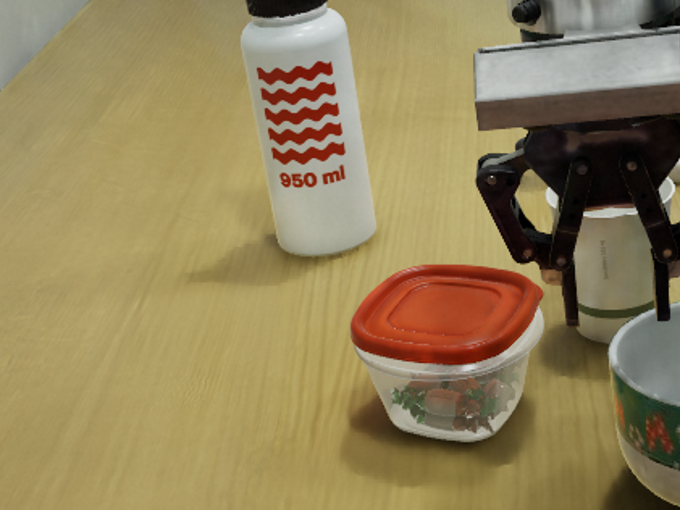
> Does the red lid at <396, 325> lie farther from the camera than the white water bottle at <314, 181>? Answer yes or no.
No
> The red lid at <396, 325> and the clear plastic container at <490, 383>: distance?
About 2.9 inches
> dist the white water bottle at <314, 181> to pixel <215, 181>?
About 10.3 inches
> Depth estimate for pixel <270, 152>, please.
About 42.3 inches
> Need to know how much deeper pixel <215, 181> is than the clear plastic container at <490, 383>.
About 20.6 inches
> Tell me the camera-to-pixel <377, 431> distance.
About 33.2 inches
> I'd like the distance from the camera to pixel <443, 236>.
About 43.5 inches
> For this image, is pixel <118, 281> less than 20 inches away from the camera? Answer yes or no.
No
